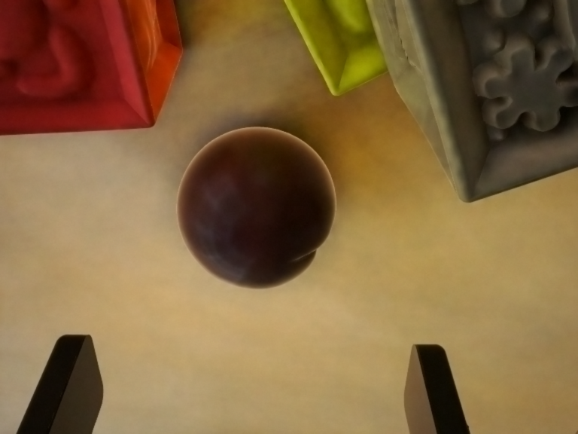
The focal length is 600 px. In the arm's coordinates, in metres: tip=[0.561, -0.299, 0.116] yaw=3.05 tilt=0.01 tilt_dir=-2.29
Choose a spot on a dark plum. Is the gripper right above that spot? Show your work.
Dark plum: pixel (249, 226)
Going straight down, the gripper lands at: (256, 251)
Error right in the image ≈ -0.003 m
Error up in the image ≈ 0.008 m
Image right, in the arm's axes = (cos(yaw), sin(yaw)) = (cos(3.05), sin(3.05)) = (-0.996, 0.091)
Image up, in the arm's axes = (-sin(yaw), cos(yaw)) = (-0.091, -0.996)
Move = error right × image right + error up × image up = -0.003 × (-0.996, 0.091) + 0.008 × (-0.091, -0.996) = (0.002, -0.008) m
New position = tip + move = (0.561, -0.299) + (0.002, -0.008) = (0.563, -0.307) m
Length of the move = √(0.002² + (-0.008)²) = 0.008 m
Lined up (within 0.02 m)? 0.008 < 0.02, so yes
